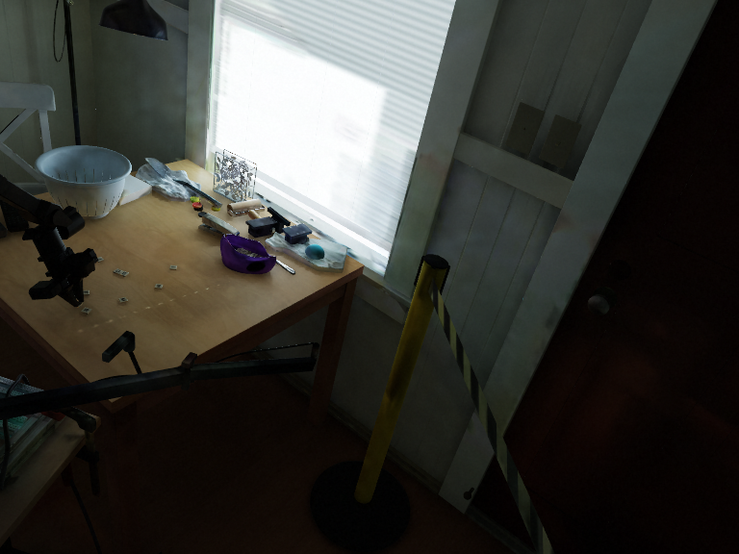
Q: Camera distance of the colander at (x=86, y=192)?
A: about 1.72 m
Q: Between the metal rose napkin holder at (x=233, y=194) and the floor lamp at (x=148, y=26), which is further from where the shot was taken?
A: the metal rose napkin holder
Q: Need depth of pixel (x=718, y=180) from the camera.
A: about 1.28 m
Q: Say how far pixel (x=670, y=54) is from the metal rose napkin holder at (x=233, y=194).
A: about 1.42 m
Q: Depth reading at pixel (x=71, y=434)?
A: about 1.19 m
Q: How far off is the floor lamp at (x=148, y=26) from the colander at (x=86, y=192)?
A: about 0.55 m
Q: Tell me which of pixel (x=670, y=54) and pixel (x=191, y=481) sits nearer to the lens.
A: pixel (x=670, y=54)
